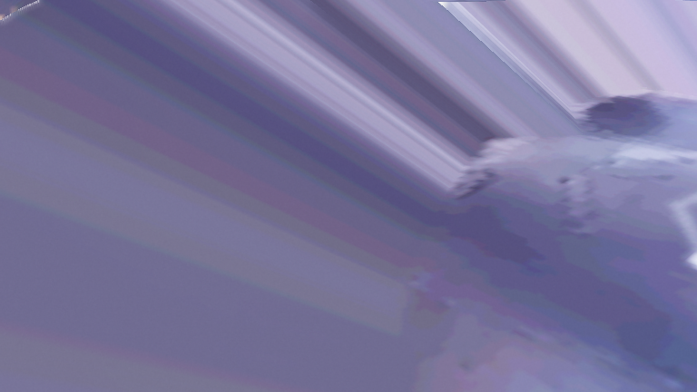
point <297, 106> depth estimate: 99 millimeters.
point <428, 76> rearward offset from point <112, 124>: 59 millimeters.
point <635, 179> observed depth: 117 millimeters.
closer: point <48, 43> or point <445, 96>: Point <48, 43>.
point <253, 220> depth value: 79 millimeters.
